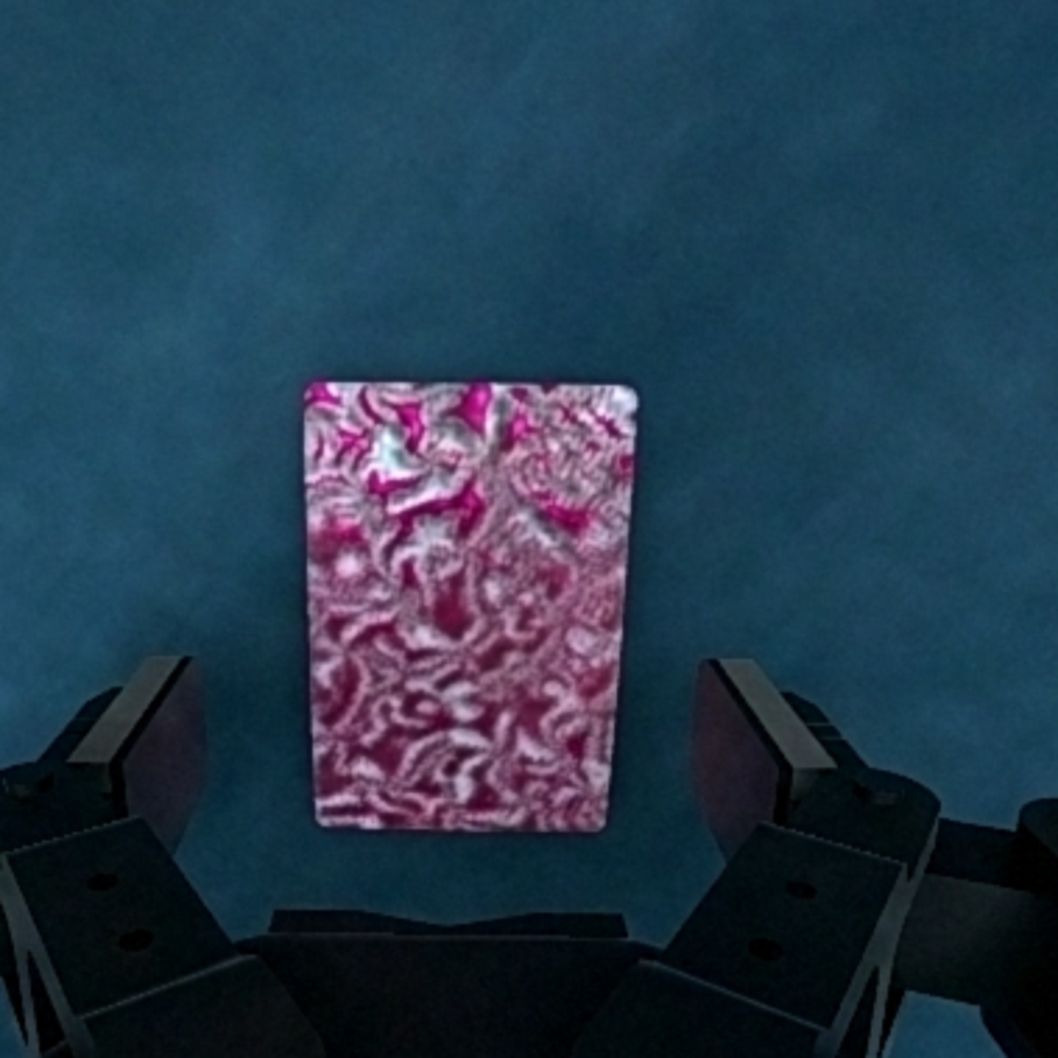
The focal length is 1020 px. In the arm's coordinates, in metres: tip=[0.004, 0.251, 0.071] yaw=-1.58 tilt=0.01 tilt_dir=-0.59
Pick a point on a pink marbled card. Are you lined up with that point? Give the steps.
Pink marbled card: pixel (411, 587)
Going straight down, the gripper lands at: (446, 648)
Error right in the picture ≈ -0.006 m
Error up in the picture ≈ 0.011 m
Picture right, in the arm's axes = (cos(yaw), sin(yaw)) = (cos(-1.58), sin(-1.58)) = (-0.009, -1.000)
Picture up, in the arm's axes = (-sin(yaw), cos(yaw)) = (1.000, -0.009)
Move = error right · picture right + error up · picture up = -0.006 · (-0.009, -1.000) + 0.011 · (1.000, -0.009) = (0.011, 0.006) m
New position = tip + move = (0.004, 0.251) + (0.011, 0.006) = (0.015, 0.257) m
Distance to move = √(0.011² + 0.006²) = 0.013 m
Lined up (within 0.02 m)? 0.013 < 0.02, so yes
